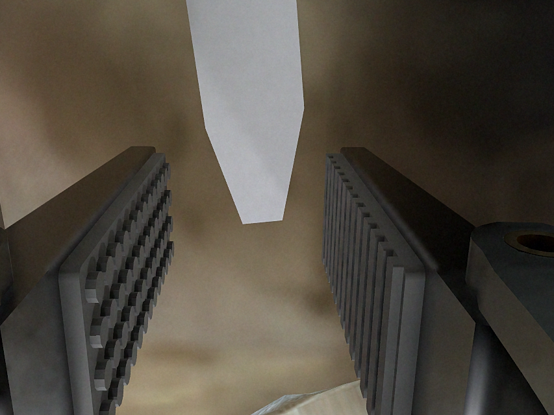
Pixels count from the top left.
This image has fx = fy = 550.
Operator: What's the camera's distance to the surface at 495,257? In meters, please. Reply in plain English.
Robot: The surface at 495,257 sits 0.042 m from the camera.
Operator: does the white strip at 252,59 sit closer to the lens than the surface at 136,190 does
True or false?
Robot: false
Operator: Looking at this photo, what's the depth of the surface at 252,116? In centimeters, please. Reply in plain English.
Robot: Seen from the camera, the surface at 252,116 lies at a depth of 10.4 cm.
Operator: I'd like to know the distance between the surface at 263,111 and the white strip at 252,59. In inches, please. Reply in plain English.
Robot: The distance separating the surface at 263,111 and the white strip at 252,59 is roughly 0.4 in.
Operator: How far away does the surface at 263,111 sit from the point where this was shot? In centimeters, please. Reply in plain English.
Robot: In camera coordinates, the surface at 263,111 has a depth of 10.4 cm.
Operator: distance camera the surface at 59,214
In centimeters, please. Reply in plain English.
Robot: The depth of the surface at 59,214 is 6.4 cm.
